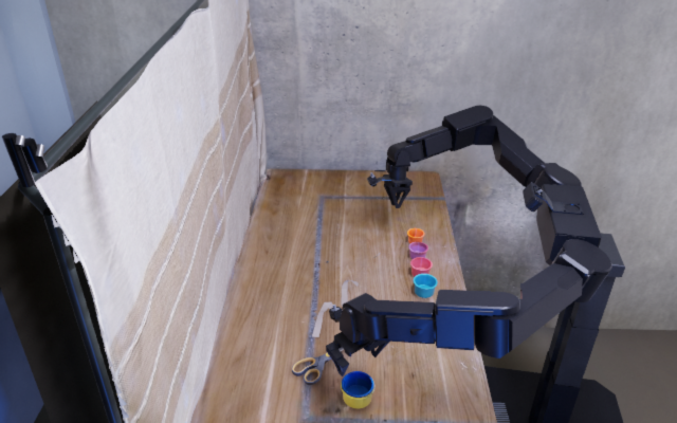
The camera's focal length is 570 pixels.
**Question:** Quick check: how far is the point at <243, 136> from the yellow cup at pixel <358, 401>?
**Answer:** 1.0 m

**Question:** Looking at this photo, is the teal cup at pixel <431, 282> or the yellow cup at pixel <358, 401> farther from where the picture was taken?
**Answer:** the teal cup

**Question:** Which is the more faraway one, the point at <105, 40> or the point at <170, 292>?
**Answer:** the point at <105, 40>

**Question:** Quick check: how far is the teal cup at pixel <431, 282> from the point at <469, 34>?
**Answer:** 1.0 m

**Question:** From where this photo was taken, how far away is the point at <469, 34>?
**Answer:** 2.1 m

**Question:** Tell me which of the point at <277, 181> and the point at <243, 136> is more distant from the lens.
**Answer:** the point at <277, 181>

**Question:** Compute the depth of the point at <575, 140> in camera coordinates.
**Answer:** 2.3 m

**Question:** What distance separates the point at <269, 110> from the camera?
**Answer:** 2.3 m

